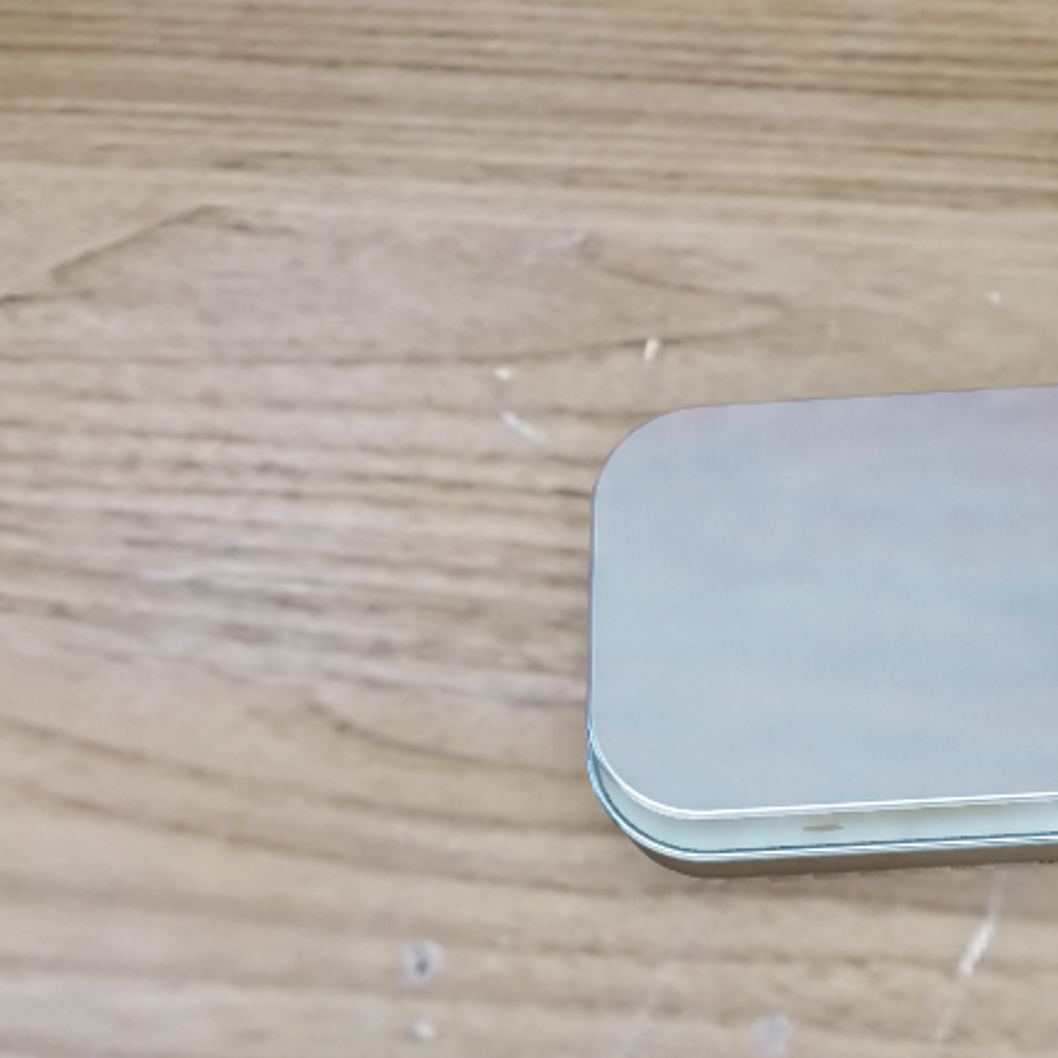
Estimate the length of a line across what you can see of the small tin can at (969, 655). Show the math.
Physical size ~ 6.2 cm
Opposite edges: (956, 390), (981, 865)
Size in pixels = sqrt((981 - 956)**2 + (865 - 390)**2) = 476 px
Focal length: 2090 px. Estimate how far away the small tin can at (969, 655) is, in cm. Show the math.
Distance from the camera = focal length * physical size / size in pixels = 2090 * 6.2 / 476 = 27.2 cm
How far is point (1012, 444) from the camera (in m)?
0.276
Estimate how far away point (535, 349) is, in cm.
31.6
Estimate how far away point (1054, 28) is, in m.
0.347
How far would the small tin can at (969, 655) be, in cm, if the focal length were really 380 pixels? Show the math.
Distance from the camera = focal length * physical size / size in pixels = 380 * 6.2 / 476 = 4.9 cm
